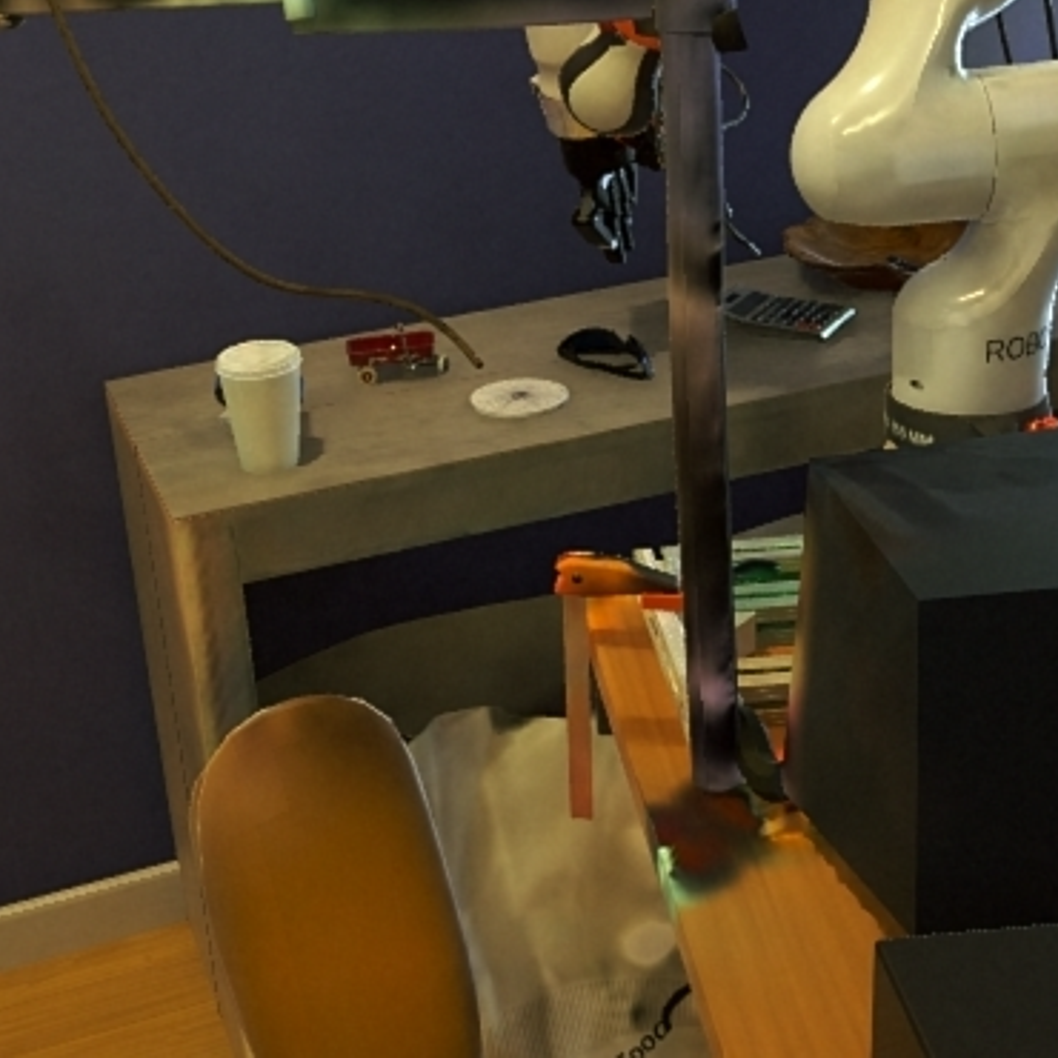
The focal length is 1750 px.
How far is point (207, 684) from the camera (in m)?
1.736
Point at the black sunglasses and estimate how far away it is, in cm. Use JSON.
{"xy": [587, 341], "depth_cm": 198.3}
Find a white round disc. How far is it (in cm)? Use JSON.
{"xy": [493, 398], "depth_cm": 186.7}
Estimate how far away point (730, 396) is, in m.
1.825
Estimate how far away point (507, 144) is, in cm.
214.5
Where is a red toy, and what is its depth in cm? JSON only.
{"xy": [401, 344], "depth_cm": 200.0}
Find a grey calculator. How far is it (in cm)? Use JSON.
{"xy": [739, 315], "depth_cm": 200.5}
